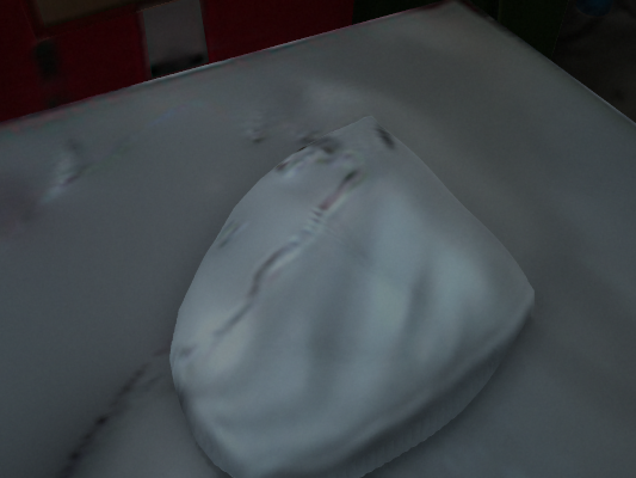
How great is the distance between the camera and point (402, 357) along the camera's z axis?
0.683 feet

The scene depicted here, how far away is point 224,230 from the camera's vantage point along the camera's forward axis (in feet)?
0.816

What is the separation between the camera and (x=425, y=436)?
213mm

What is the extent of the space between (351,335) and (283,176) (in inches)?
2.78

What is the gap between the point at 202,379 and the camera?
0.682 feet

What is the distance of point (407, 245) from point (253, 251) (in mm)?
46

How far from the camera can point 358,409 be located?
19.8 cm

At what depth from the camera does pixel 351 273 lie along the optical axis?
0.734ft

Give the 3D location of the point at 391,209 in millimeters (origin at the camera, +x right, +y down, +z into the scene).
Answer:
(22, -9, 237)

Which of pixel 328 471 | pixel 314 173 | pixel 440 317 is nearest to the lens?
pixel 328 471

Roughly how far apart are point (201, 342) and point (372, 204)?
6.8 centimetres

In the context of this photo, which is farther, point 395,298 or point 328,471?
point 395,298

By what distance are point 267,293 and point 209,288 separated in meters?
0.020

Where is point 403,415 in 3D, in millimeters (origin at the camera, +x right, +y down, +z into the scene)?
(22, 46, 203)

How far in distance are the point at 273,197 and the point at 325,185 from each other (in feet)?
0.059

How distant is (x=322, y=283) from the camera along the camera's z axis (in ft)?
0.716

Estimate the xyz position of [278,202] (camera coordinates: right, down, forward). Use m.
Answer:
(-0.012, -0.011, 0.241)

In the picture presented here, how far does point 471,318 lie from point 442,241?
0.026 meters

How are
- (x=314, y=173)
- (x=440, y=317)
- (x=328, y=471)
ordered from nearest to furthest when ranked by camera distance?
(x=328, y=471) < (x=440, y=317) < (x=314, y=173)

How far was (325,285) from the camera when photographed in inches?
8.59

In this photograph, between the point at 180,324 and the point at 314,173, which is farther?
the point at 314,173

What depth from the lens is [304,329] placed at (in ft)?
0.699

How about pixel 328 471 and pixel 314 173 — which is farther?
pixel 314 173
